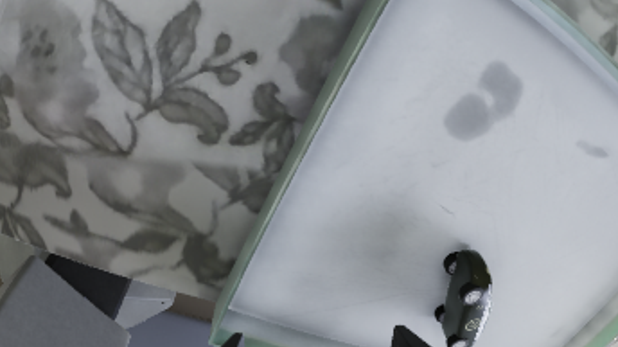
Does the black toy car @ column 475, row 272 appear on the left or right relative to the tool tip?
right
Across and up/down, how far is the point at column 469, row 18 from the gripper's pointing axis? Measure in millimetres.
67mm to the right, 106mm up
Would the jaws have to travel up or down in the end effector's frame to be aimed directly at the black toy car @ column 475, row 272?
down
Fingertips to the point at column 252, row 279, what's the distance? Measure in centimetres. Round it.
11cm
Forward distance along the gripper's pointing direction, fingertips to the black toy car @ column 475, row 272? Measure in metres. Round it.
0.07m
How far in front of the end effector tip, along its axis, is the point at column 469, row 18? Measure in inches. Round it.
3in
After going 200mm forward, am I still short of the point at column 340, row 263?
no
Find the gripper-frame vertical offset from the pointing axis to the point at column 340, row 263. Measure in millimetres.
26mm down
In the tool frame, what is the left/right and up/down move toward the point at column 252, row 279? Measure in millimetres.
34mm to the left, 39mm down
